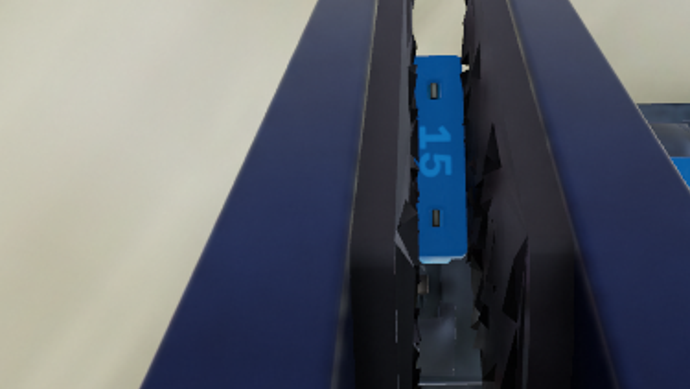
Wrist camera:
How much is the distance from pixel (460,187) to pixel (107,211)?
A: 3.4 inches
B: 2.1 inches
A
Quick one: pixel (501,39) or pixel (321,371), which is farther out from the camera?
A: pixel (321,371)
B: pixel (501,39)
B
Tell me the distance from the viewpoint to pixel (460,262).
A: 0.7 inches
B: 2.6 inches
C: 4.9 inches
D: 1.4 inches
C
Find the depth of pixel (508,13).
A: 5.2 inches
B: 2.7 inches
B
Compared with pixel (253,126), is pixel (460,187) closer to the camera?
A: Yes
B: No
A
